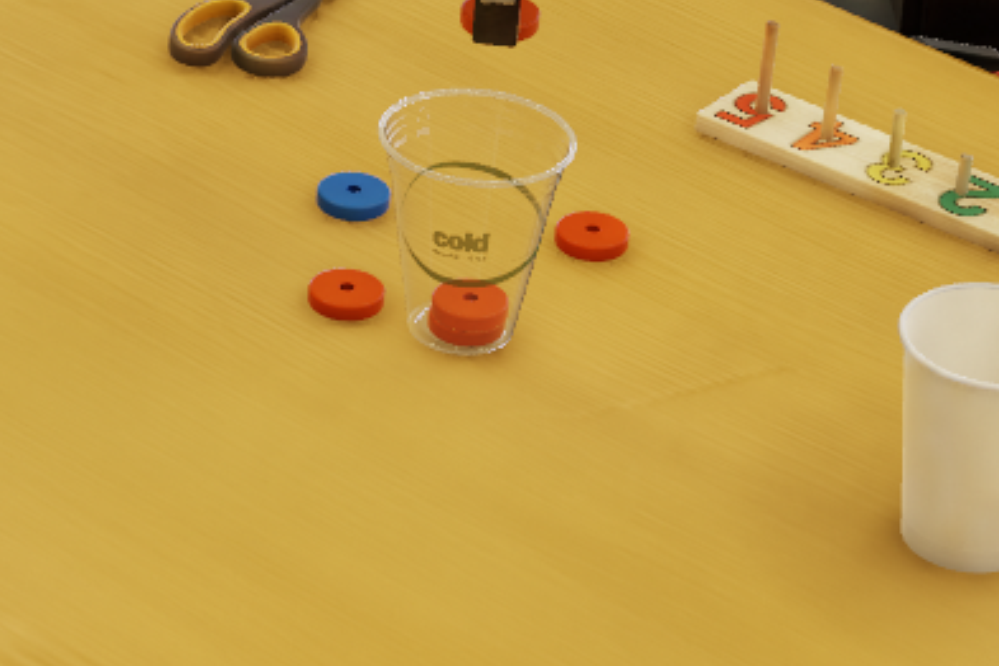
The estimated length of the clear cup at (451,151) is 0.4 feet.
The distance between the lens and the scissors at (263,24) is 7.6 feet.
